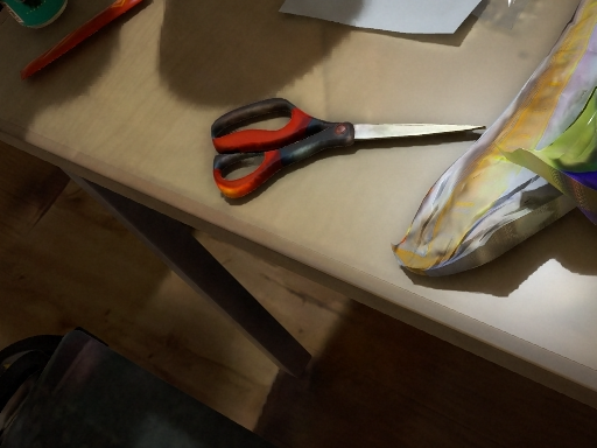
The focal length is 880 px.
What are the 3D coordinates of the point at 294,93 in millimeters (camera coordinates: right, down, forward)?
(-3, -97, 656)

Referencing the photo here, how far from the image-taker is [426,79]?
0.61 m

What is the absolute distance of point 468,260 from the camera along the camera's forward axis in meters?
0.51

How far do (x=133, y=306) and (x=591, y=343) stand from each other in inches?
49.82

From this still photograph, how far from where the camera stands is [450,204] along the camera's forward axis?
0.53 m

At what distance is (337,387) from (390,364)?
0.299 ft

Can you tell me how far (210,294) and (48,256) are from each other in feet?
2.40

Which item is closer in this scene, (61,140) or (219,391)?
(61,140)

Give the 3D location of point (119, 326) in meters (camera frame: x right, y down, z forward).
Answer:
(-0.331, 0.189, 1.633)

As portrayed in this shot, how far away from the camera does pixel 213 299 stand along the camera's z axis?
1.20 metres

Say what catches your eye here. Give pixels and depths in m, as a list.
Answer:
- scissors (327, 134): 0.609 m

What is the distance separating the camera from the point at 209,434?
34.19 inches

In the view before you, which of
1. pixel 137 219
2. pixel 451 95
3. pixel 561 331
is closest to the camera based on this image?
pixel 561 331

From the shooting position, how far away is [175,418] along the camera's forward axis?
0.89m

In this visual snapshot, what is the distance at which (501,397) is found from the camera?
1.27 meters

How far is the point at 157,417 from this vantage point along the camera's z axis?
904mm

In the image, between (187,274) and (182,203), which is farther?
(187,274)

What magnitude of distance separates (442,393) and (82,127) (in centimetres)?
76.8
